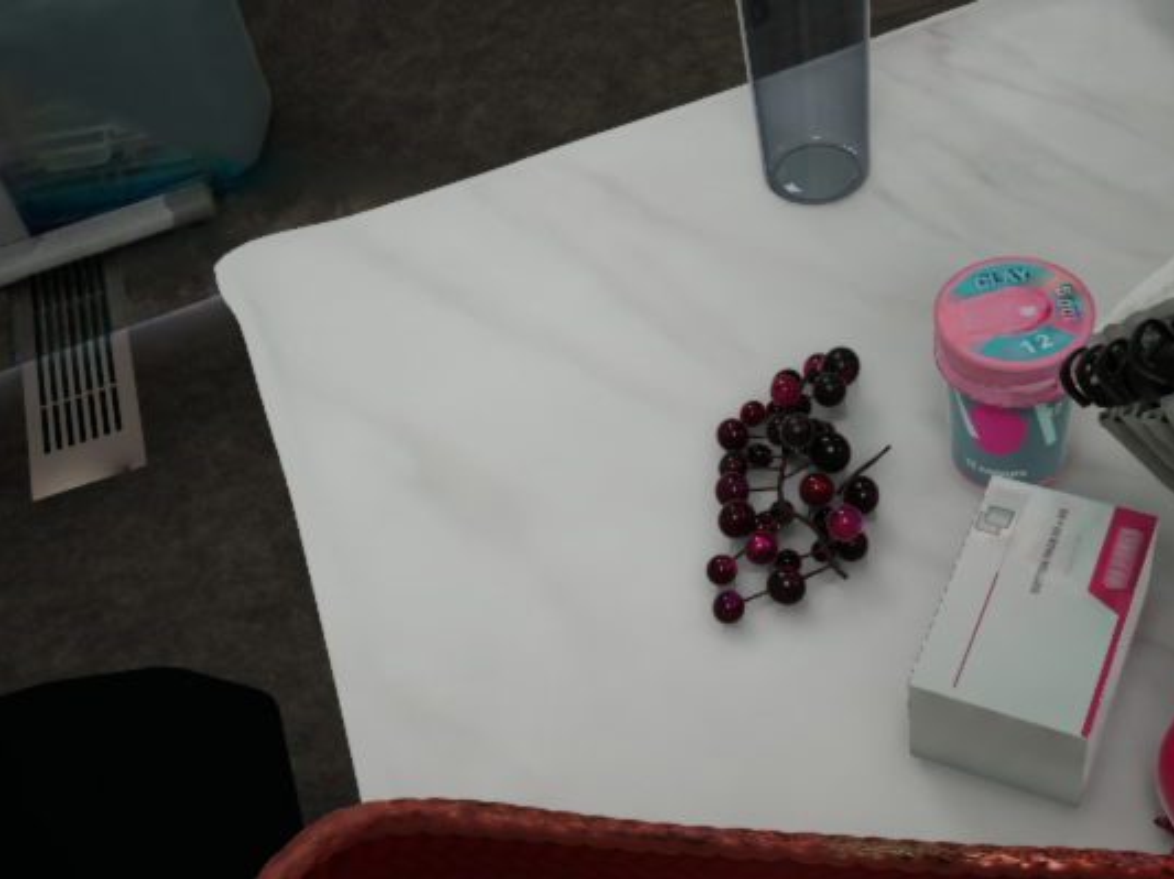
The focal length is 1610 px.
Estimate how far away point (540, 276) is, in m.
0.976
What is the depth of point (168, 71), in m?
2.037
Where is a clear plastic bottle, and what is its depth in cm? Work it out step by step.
Location: (820, 67)
Endpoints: (751, 102), (869, 101)
Apparent size = √((869 − 751)² + (102 − 101)²) = 118 px
Actual size ≈ 6.9 cm
Distance from the camera = focal length × actual size ÷ apparent size = 1610 × 6.9 ÷ 118 = 94.1 cm
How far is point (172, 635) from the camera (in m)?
1.739
